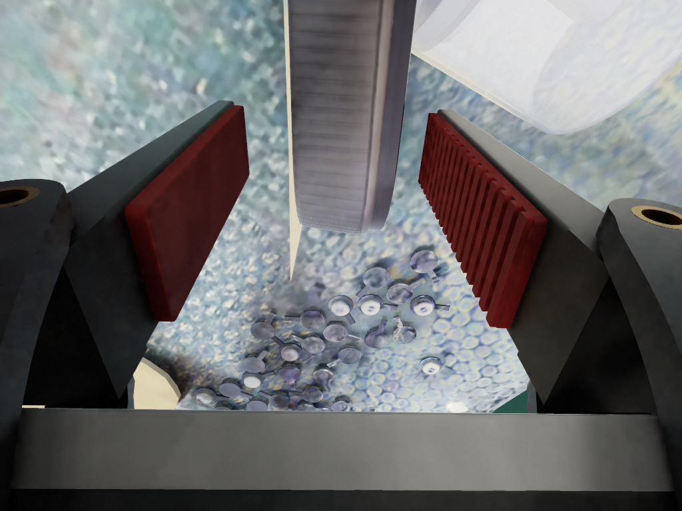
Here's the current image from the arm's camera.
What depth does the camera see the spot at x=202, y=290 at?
It's about 23.2 centimeters away.
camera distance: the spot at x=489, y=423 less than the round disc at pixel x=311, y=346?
Yes
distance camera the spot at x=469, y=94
Its depth is about 17.3 centimeters.
